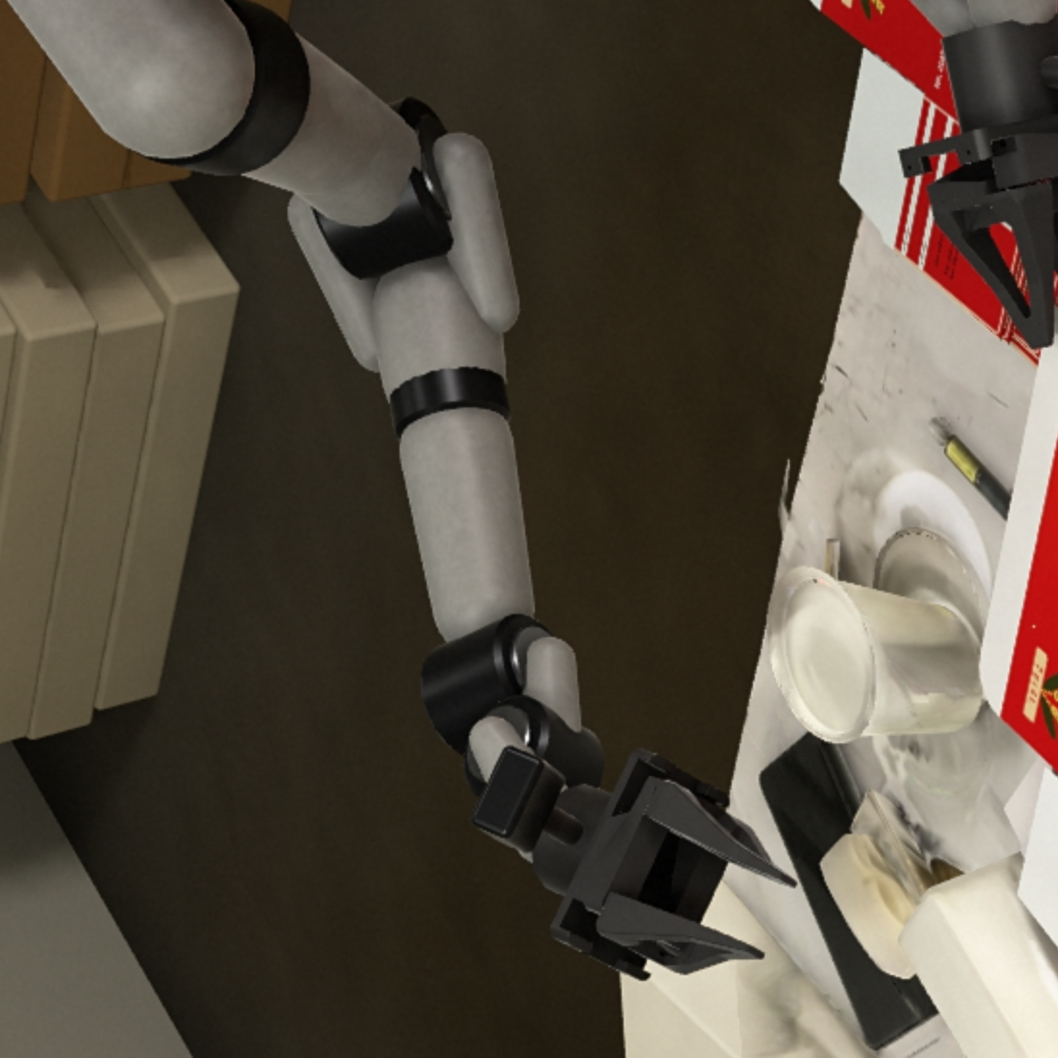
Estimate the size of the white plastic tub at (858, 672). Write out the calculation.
Real size: about 12.0 cm
Edges: (766, 638), (980, 701)
Size in pixels = sqrt((980 - 766)^2 + (701 - 638)^2) = 223 px
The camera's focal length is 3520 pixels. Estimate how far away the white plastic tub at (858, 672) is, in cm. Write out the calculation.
Distance = focal length * real size / size in pixels = 3520 * 12.0 / 223 = 189.4 cm
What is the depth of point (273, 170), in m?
1.77
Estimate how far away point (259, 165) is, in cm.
173.9
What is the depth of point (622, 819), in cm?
171.8
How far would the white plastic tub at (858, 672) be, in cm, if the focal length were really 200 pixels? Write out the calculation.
Distance = focal length * real size / size in pixels = 200 * 12.0 / 223 = 10.8 cm
